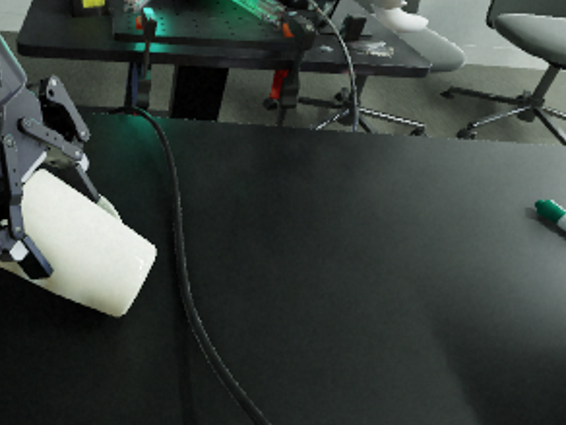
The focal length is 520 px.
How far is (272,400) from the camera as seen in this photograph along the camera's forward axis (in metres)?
0.394

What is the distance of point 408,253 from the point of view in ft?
1.876

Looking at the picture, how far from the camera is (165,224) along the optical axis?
50.5 centimetres

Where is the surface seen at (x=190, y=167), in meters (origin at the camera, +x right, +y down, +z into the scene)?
(-0.107, -0.050, 0.592)

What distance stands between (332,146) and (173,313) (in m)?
0.357

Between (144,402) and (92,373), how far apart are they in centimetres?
4.2

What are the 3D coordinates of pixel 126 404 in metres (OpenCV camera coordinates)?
(-0.107, 0.131, 0.352)

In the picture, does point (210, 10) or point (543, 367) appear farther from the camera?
point (210, 10)

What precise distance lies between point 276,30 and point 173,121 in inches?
10.81

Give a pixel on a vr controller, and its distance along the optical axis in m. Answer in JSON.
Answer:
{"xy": [390, 2], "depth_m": 0.861}

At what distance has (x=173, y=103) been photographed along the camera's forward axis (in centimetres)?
86.8

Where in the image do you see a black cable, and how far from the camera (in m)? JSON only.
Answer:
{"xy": [237, 392], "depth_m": 0.348}

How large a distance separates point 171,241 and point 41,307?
14.1cm

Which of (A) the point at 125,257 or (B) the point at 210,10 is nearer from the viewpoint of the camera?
(A) the point at 125,257

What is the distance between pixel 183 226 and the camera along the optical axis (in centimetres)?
51.0

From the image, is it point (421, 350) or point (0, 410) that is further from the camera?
point (421, 350)

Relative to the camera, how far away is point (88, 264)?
346 mm

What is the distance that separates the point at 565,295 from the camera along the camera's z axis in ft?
1.912

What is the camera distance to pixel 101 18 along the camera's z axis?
31.13 inches

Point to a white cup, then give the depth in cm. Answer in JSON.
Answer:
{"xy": [117, 259], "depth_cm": 35.6}
